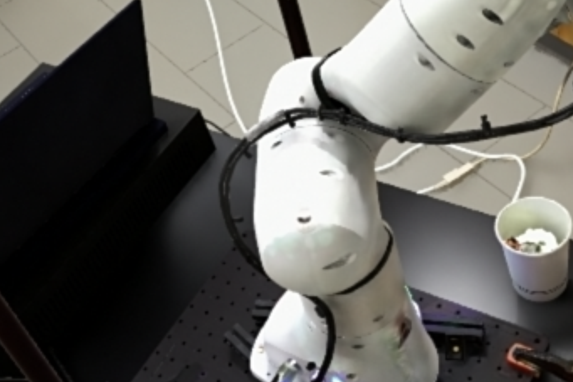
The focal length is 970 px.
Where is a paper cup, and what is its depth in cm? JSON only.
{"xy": [535, 275], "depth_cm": 114.1}
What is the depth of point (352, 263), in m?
0.800
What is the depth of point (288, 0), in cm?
127.0
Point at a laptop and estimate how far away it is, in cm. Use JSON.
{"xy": [24, 189], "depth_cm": 123.4}
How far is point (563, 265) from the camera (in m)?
1.146
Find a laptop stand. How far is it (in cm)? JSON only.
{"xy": [126, 204], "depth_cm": 137.1}
